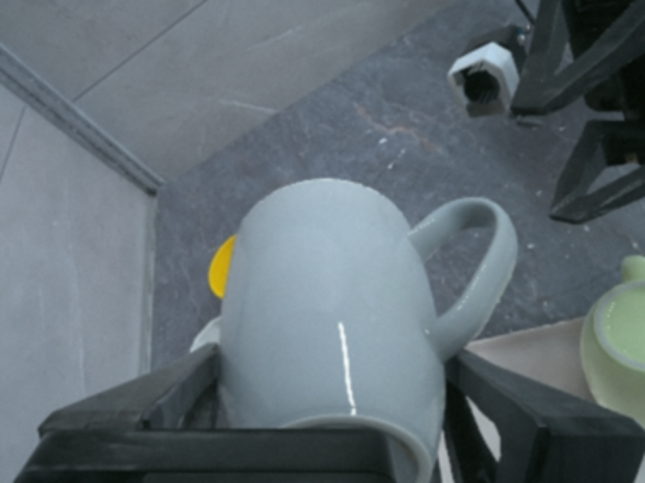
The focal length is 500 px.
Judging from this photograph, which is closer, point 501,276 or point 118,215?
point 501,276

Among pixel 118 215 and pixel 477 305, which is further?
pixel 118 215

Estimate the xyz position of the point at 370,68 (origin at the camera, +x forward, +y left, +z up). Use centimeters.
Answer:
(73.6, -6.9, 25.1)

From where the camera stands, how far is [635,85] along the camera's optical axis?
0.787 feet

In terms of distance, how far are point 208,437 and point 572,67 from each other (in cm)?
17.5

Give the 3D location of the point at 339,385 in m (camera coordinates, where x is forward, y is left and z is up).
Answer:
(0.127, -0.004, -0.036)

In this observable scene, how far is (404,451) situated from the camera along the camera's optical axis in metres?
0.14

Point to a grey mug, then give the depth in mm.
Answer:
(307, 247), 163 mm

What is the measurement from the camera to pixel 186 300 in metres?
0.67

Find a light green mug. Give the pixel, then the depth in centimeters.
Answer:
(627, 368), 28.6 centimeters

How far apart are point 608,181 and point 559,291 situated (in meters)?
0.12

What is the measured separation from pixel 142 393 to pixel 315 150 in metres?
0.61

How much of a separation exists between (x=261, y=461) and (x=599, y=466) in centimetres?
7.0

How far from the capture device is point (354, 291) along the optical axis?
0.483ft

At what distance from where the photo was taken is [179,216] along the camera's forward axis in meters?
0.78

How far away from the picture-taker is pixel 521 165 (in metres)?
0.52

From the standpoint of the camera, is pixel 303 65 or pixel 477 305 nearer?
pixel 477 305

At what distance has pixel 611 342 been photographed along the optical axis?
0.30 meters

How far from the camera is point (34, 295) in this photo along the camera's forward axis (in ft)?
1.92
